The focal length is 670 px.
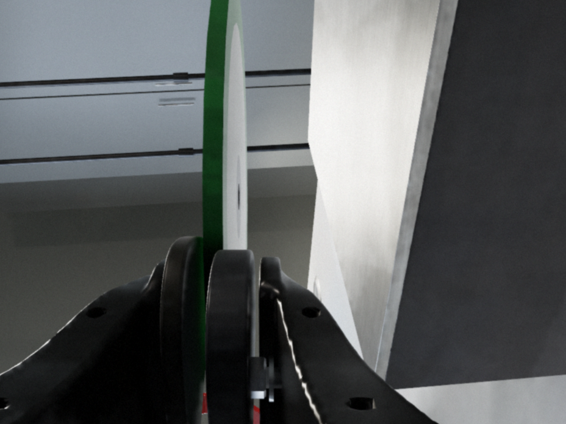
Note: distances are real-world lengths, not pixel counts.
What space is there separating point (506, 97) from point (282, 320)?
3.20 inches

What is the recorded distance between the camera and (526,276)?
0.636 feet

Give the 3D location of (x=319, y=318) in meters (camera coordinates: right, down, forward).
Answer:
(0.006, 0.017, 0.105)

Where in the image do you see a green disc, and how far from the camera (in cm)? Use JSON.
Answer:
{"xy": [224, 165], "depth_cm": 13.7}

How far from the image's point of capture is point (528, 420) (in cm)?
32.2

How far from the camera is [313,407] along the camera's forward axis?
0.257 ft

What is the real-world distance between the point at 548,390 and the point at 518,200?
0.535ft

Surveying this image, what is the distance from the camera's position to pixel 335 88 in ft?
0.834

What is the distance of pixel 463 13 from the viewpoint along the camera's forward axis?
13.8cm

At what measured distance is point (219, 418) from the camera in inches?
4.39

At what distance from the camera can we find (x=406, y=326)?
202 mm

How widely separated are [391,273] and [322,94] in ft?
0.391

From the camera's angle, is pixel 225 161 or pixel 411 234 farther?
pixel 411 234

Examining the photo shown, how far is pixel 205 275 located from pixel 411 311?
0.280 feet

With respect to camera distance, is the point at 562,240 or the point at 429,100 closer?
the point at 429,100

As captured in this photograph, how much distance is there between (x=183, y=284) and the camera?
111mm

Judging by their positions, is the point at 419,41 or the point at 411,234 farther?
the point at 411,234

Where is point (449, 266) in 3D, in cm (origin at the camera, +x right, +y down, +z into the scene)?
(4.7, 1.5, 18.7)
